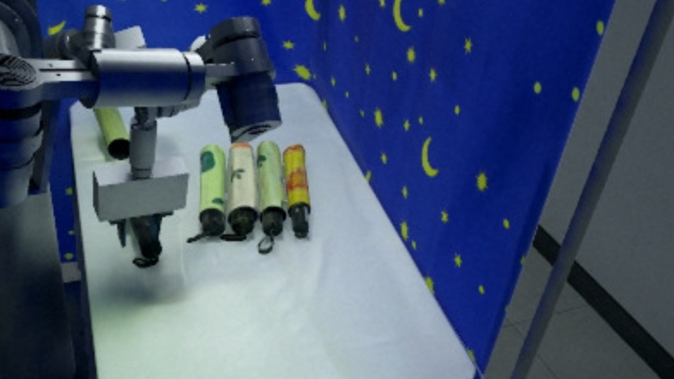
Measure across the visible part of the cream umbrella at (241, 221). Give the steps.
Actual span ≈ 7.4 cm
Endpoints: (232, 241), (249, 206)
Span in pixels = √((249 - 232)² + (241 - 206)²) = 39 px
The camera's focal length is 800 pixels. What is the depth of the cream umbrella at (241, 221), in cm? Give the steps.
Distance from the camera = focal length · actual span / span in pixels = 800 · 7.4 / 39 = 151.8 cm
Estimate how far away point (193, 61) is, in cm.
93.4
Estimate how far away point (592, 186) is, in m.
0.989
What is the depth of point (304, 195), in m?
1.560
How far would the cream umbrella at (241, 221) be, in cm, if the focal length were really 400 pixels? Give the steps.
Distance from the camera = focal length · actual span / span in pixels = 400 · 7.4 / 39 = 75.9 cm
